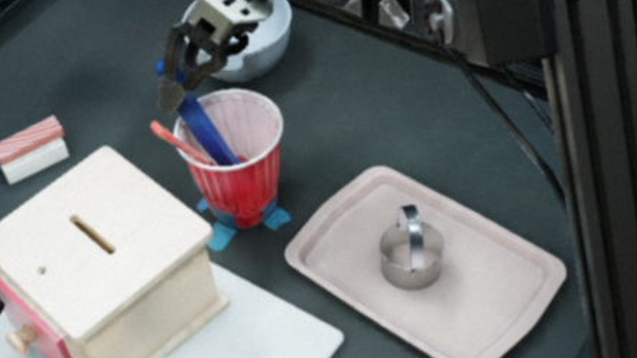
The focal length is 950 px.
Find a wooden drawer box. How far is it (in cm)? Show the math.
Pixel: (139, 280)
Endpoints: (11, 347), (185, 205)
Span in pixels = sqrt((185 - 11)^2 + (347 - 205)^2) = 225 px
Physical span ≈ 19.1 cm
Depth = focal length * physical span / span in pixels = 950 * 19.1 / 225 = 80.6 cm
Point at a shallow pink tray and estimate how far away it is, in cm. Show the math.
Pixel: (504, 273)
Endpoints: (325, 202), (531, 330)
Span in pixels = sqrt((531 - 325)^2 + (330 - 202)^2) = 243 px
Physical span ≈ 22.7 cm
Depth = focal length * physical span / span in pixels = 950 * 22.7 / 243 = 88.7 cm
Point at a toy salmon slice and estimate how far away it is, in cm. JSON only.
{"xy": [51, 129], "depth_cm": 100.5}
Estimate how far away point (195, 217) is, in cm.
79.6
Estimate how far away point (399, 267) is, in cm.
83.0
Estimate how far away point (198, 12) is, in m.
0.748
